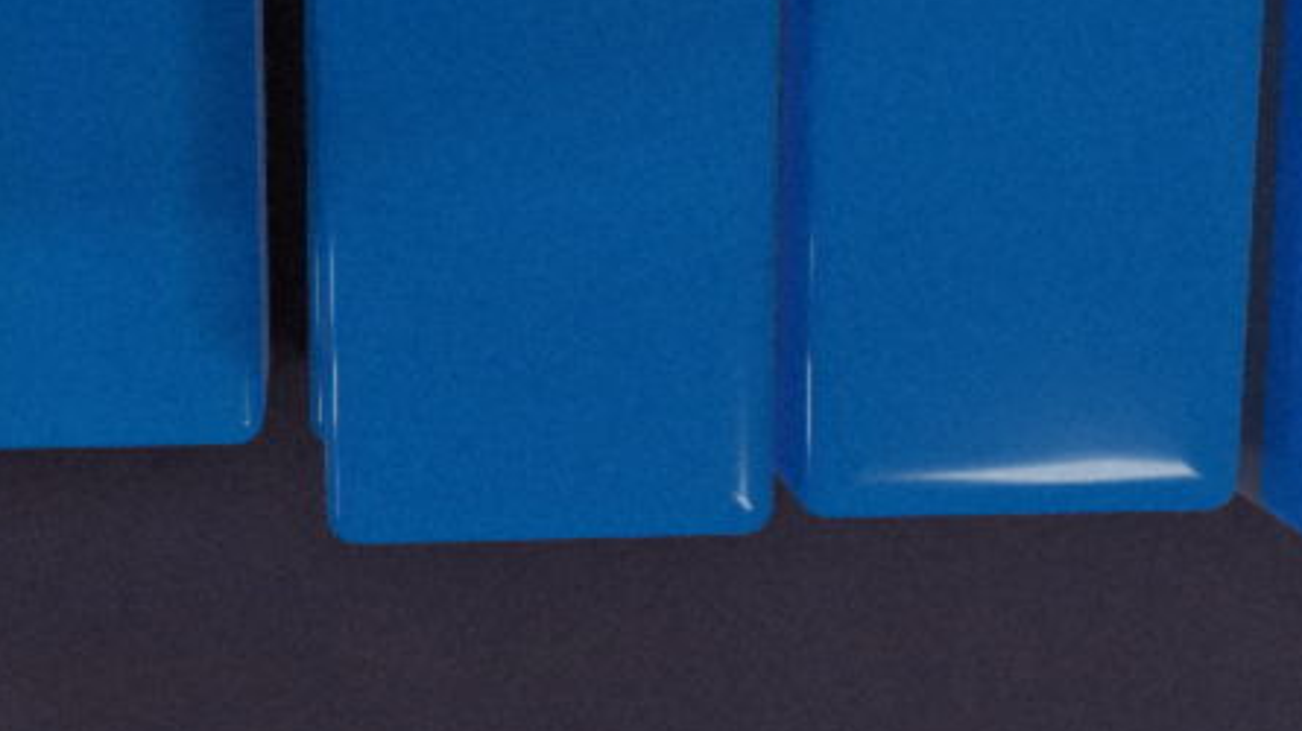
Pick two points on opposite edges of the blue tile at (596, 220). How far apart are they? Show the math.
Actual size ≈ 3.6 cm
Opposite edges: (322, 225), (778, 218)
Size in pixels = √((778 − 322)² + (225 − 218)²) = 456 px
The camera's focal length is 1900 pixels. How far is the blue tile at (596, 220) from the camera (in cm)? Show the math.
Depth = focal length × actual size / size in pixels = 1900 × 3.6 / 456 = 15.0 cm
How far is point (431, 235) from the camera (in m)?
0.15
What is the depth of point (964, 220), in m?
0.15
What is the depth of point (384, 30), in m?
0.15
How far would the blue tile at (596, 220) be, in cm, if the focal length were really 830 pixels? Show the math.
Depth = focal length × actual size / size in pixels = 830 × 3.6 / 456 = 6.6 cm
